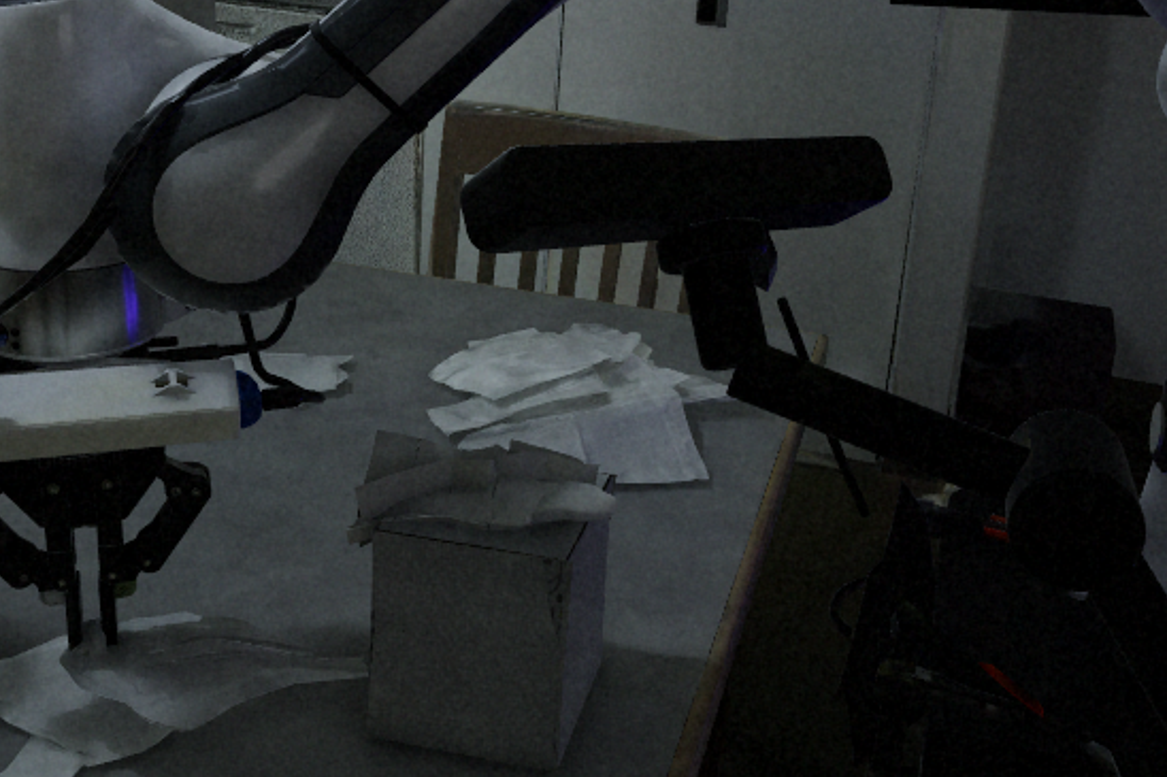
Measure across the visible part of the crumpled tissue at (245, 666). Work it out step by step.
Physical size ≈ 15.2 cm
Endpoints: (72, 679), (364, 658)
Size in the image = √((364 − 72)² + (679 − 658)²) = 293 px
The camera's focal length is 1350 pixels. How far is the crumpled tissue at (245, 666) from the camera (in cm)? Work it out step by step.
Distance = focal length × physical size / size in the image = 1350 × 15.2 / 293 = 70.0 cm
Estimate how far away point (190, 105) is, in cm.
56.2
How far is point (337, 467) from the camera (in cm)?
108.1
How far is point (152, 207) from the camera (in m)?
0.558
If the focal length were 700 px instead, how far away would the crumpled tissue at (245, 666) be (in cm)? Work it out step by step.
Distance = focal length × physical size / size in the image = 700 × 15.2 / 293 = 36.3 cm
